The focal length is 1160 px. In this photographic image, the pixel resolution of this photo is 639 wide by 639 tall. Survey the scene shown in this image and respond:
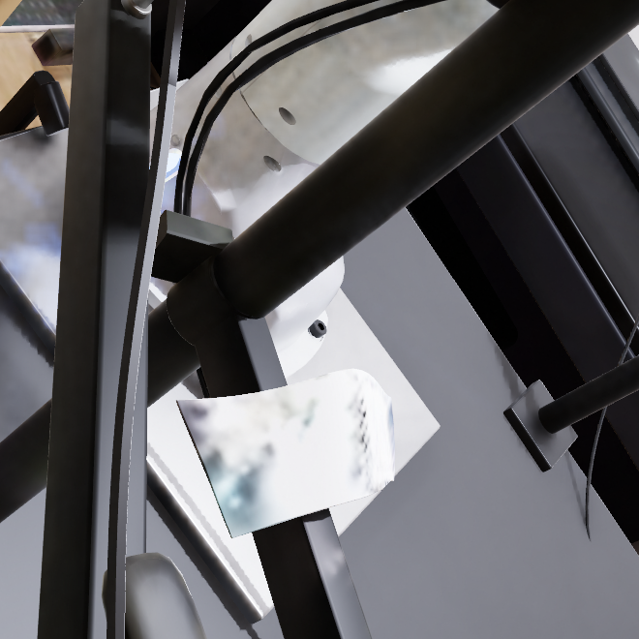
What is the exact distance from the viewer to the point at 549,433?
1.13 metres

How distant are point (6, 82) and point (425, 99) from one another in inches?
73.32

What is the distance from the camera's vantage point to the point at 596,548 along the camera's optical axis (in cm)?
111.0

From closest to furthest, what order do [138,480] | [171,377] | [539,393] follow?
[138,480]
[171,377]
[539,393]

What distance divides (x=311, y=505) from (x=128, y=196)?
0.417ft

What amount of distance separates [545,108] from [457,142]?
1.44m

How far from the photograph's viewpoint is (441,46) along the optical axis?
2.333 feet

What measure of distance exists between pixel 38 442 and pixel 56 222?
0.34 m

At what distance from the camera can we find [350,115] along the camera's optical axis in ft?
2.37

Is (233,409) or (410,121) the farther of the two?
(233,409)

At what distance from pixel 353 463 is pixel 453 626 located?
556 millimetres

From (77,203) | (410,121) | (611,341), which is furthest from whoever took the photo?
(611,341)

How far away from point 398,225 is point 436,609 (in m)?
0.40

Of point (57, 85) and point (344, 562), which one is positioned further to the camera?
point (57, 85)

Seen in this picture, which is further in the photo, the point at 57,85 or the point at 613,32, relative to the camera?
the point at 57,85

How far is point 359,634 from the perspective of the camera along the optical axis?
0.38 metres

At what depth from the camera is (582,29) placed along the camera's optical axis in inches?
12.87

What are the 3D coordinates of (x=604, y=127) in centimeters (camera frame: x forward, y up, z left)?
(183.0, 30.2, -44.9)

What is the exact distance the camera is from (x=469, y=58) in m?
0.35

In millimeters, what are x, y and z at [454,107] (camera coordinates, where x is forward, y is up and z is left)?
(352, 64, -41)

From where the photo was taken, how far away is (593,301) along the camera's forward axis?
1.66 meters

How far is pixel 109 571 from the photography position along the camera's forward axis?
21.2cm

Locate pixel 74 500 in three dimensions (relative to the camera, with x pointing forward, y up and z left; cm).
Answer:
(27.0, -4.2, 5.7)
